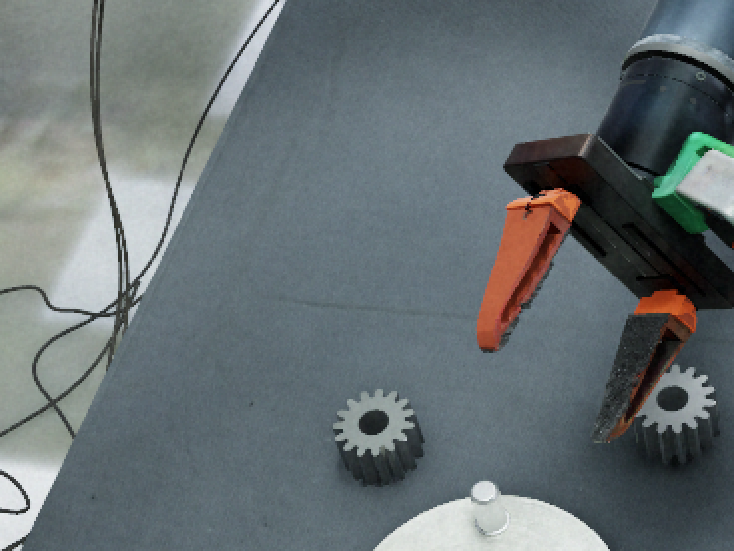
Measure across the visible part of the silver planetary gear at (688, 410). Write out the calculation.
Physical size ~ 4.2 cm
Edges: (660, 452), (708, 381)
Size in pixels = sqrt((708 - 660)**2 + (452 - 381)**2) = 86 px
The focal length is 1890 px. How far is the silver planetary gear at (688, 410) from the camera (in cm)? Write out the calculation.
Distance = focal length * physical size / size in pixels = 1890 * 4.2 / 86 = 92.3 cm
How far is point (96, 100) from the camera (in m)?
2.22
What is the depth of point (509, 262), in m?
0.77
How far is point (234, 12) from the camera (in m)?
2.66
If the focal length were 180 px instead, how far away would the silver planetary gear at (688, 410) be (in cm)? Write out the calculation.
Distance = focal length * physical size / size in pixels = 180 * 4.2 / 86 = 8.8 cm
